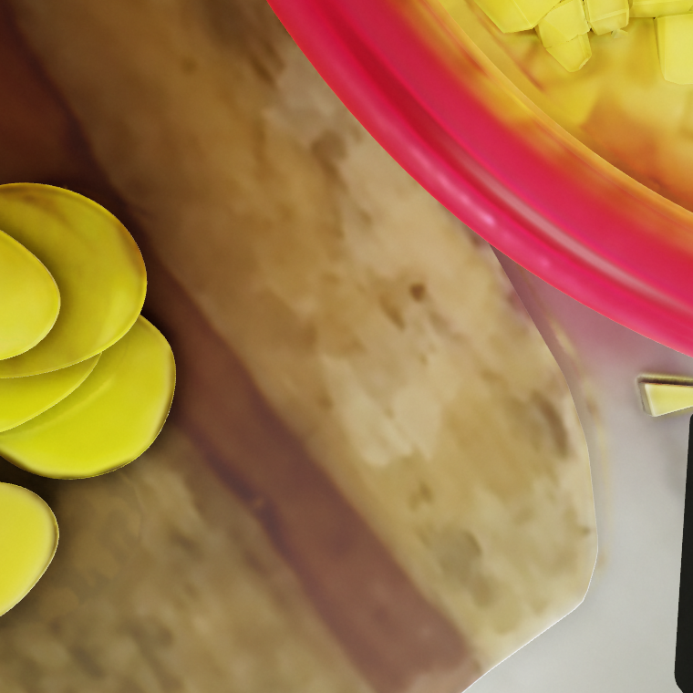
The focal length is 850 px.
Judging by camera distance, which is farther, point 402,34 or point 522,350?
point 522,350

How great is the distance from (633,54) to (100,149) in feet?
0.472

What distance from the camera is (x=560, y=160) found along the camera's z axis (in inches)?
6.43

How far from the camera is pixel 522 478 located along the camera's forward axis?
26.2 cm

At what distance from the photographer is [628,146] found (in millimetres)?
224

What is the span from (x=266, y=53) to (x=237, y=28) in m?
0.010

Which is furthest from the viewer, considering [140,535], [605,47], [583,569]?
[583,569]

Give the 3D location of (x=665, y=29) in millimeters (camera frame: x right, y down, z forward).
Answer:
(81, -81, 221)

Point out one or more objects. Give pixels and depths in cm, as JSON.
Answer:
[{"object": "red plastic bowl", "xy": [453, 136], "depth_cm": 15.9}, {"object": "potato chunk", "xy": [667, 399], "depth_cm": 29.0}]

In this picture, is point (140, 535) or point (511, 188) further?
point (140, 535)

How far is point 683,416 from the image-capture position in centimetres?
29.7

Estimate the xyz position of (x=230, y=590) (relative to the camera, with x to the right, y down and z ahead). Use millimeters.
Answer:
(-34, 71, 247)

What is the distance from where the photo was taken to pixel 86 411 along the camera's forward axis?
22.6 cm

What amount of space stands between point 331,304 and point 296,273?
0.014 metres

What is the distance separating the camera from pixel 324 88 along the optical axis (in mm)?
243

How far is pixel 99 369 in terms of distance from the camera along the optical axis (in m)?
0.226

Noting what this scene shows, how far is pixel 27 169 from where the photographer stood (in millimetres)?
229

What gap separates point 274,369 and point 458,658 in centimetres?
10.6
